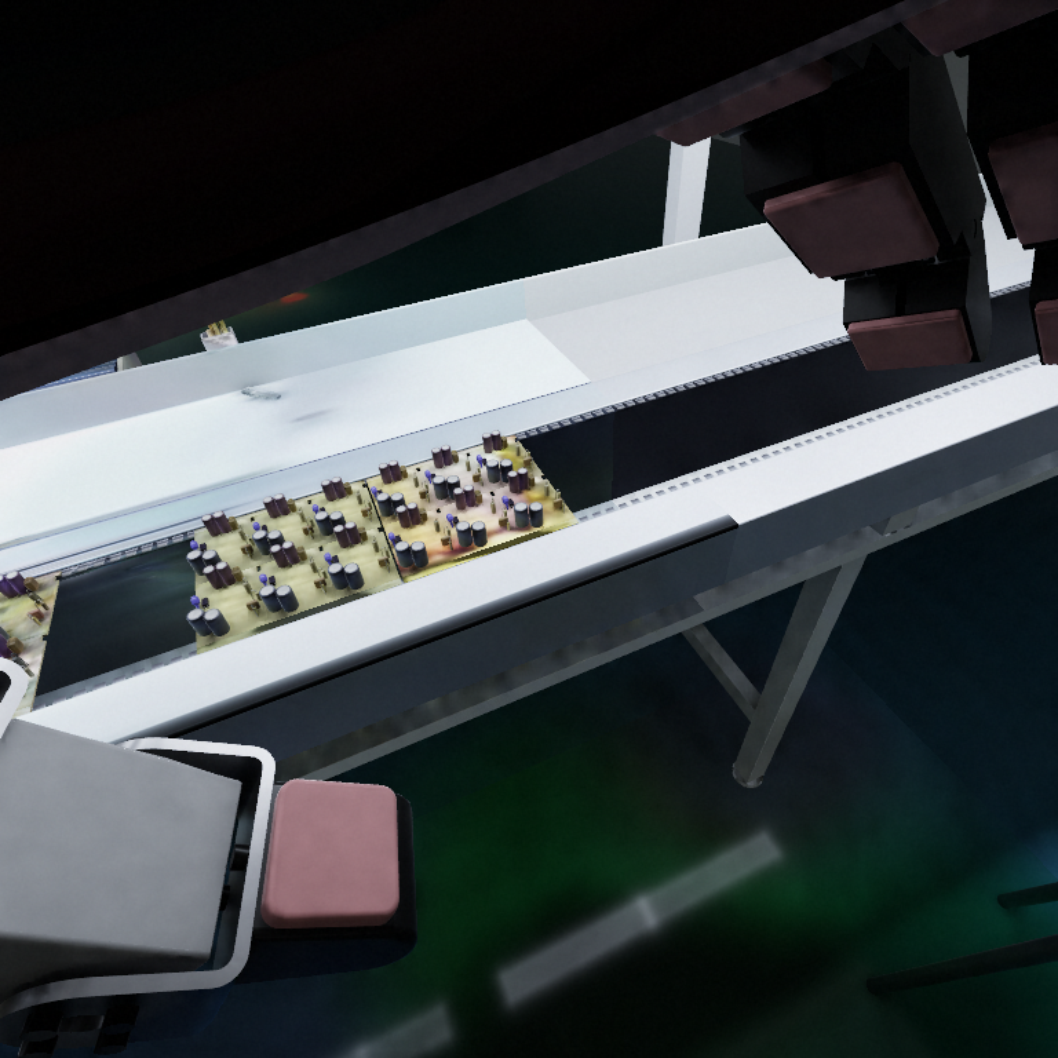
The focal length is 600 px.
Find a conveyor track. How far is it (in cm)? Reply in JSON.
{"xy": [245, 685], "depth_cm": 40.8}
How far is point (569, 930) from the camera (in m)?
0.997
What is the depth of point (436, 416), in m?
0.636
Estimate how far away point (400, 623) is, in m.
0.439
